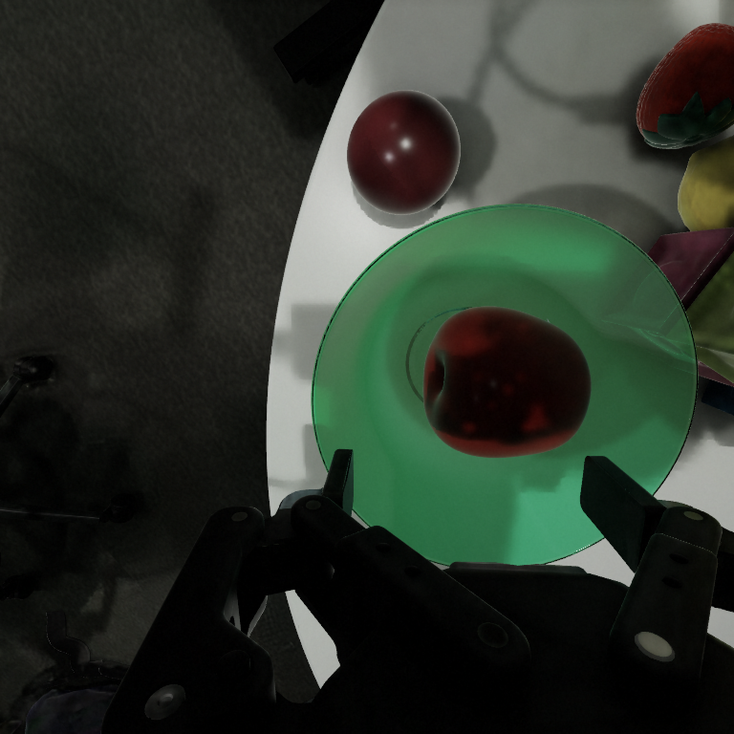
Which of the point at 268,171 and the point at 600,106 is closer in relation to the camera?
the point at 600,106

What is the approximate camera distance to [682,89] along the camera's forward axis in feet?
0.586

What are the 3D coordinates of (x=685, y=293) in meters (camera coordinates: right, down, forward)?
(0.146, -0.034, 0.190)

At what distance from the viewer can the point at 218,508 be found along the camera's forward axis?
3.658 ft

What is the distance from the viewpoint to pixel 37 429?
107.0cm

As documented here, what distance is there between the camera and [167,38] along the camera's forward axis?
85.4 cm

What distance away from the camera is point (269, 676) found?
65mm

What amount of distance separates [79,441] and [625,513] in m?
1.267

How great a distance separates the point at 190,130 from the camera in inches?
35.19

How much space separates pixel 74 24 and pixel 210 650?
122.9 cm

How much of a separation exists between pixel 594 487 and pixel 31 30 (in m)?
1.284

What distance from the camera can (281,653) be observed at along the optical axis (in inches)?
48.31

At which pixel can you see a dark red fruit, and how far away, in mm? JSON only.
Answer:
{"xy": [408, 127], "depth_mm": 170}

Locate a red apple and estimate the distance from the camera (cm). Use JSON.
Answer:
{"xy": [518, 365], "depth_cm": 17.1}

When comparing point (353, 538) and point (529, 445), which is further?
point (529, 445)

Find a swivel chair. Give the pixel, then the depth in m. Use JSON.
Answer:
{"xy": [117, 513], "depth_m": 1.054}

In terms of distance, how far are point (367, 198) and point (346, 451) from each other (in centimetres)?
12.0

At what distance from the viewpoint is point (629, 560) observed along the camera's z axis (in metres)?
0.123

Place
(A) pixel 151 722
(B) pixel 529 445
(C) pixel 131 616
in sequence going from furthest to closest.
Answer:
(C) pixel 131 616
(B) pixel 529 445
(A) pixel 151 722

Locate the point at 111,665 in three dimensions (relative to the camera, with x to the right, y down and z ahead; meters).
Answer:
(-0.761, 0.889, 1.231)

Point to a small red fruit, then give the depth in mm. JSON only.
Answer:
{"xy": [676, 117], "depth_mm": 183}
